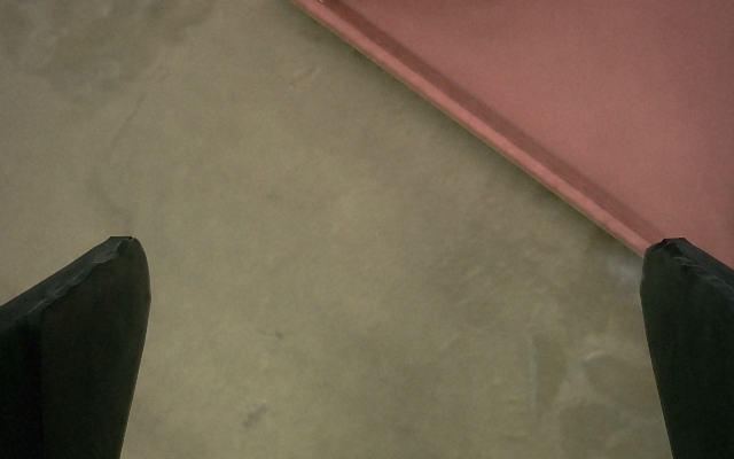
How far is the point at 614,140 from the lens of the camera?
0.236 meters

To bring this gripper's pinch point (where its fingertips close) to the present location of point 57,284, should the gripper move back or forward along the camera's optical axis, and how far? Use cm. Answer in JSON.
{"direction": "back", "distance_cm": 2.1}

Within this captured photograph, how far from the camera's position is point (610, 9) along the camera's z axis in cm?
24.0

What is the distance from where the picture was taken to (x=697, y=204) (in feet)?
0.765

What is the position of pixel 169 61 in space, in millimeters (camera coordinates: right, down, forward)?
(-56, -48, 250)

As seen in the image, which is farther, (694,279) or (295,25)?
(295,25)

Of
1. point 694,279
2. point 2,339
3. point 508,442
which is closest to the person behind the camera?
point 2,339

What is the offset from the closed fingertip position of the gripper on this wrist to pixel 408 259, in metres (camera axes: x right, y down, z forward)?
(0.007, 0.009, 0.095)

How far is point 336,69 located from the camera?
248 millimetres

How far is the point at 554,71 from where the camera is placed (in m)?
0.239

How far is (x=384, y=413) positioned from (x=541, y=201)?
0.071 m

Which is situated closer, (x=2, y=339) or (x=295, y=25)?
(x=2, y=339)

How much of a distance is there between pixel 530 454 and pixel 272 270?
0.085 meters

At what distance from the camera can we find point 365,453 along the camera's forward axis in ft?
0.772

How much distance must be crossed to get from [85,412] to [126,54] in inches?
5.85

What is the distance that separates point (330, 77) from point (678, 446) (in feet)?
0.483

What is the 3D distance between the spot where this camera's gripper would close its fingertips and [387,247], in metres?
0.096

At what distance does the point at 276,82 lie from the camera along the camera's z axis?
24.8 cm

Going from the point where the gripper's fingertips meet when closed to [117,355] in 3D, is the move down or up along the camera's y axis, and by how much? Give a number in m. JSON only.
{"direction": "down", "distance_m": 0.020}

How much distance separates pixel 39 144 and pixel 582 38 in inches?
6.05

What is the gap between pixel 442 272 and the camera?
24.0 cm

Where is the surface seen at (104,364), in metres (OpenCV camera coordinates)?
(-0.040, 0.020, 0.134)

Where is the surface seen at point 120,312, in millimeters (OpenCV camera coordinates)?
(-39, 13, 141)

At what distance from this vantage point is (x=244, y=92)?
24.8 cm

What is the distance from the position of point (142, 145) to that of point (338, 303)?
7.1cm

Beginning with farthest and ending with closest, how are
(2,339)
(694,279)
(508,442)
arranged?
(508,442)
(694,279)
(2,339)

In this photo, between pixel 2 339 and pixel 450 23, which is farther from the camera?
pixel 450 23
